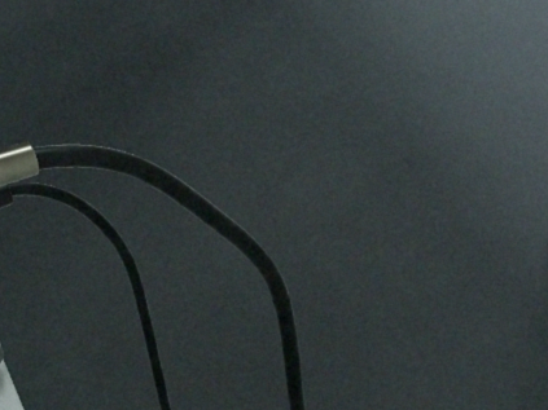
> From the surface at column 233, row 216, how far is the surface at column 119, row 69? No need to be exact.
About 1 ft.
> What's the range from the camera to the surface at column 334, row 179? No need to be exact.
About 5 ft.
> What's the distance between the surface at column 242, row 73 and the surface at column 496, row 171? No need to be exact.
About 1 ft.
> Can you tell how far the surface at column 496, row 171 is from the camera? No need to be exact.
About 5 ft.
